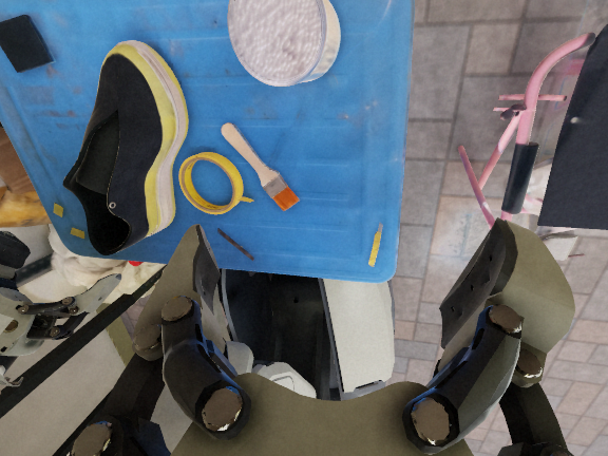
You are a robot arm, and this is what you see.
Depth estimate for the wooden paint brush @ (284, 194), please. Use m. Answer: 0.390 m
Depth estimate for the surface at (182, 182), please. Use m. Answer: 0.410 m
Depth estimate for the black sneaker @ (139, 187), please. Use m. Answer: 0.371 m
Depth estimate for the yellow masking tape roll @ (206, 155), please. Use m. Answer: 0.380 m
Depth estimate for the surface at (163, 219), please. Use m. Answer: 0.439 m
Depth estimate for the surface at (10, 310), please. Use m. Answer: 0.311 m
